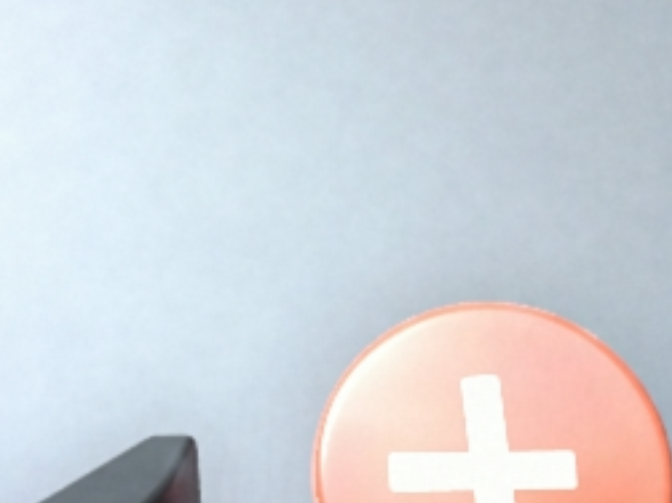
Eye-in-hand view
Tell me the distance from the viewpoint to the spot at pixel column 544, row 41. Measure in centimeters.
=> 14.3 cm
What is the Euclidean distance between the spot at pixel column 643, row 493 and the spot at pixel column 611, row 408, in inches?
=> 0.3 in
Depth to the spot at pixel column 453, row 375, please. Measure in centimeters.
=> 9.7 cm
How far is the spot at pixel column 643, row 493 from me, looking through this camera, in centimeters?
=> 9.3 cm
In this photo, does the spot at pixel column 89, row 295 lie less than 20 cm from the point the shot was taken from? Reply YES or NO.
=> YES
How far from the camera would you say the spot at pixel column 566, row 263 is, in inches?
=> 5.3 in
